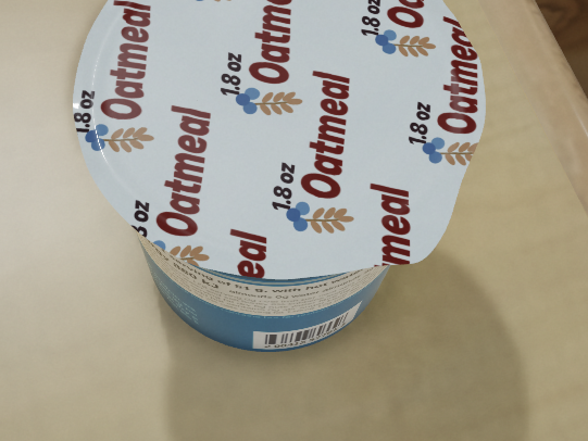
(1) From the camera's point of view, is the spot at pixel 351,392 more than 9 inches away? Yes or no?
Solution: Yes.
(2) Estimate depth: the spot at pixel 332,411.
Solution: 13.1 inches.
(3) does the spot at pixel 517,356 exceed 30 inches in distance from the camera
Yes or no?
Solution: No.
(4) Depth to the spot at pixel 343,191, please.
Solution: 10.6 inches.
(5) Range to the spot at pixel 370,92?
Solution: 11.0 inches.
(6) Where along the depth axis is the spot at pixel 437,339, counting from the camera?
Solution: 13.5 inches.
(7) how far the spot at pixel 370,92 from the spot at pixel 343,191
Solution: 1.1 inches.
